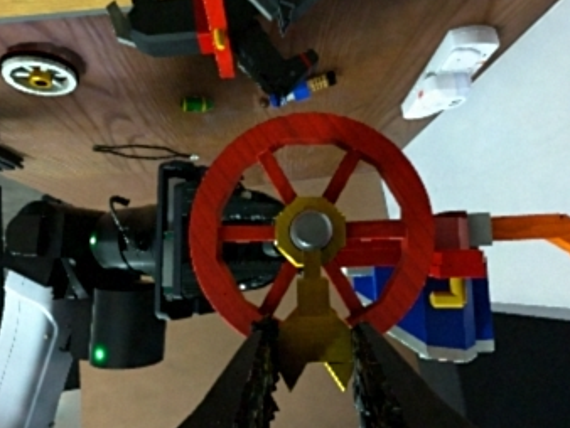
EE-frame delta to the white wheel at pixel (39,71) ... left by 27.5 centimetres, up by 2.7 centimetres, forward by 34.7 centimetres
Image vertical correction to aim the gripper at the red wheel at pixel (415,214) ... up
the red wheel at pixel (415,214) horizontal offset from tool tip ... right by 3.0 centimetres
axial distance tip to the red wheel at pixel (415,214) ... 2.8 centimetres
remaining stroke from the jaw tips to the red curved toy at pixel (457,262) ... 3.7 centimetres
the red curved toy at pixel (457,262) offset from gripper (L/R) ... right by 5.0 centimetres
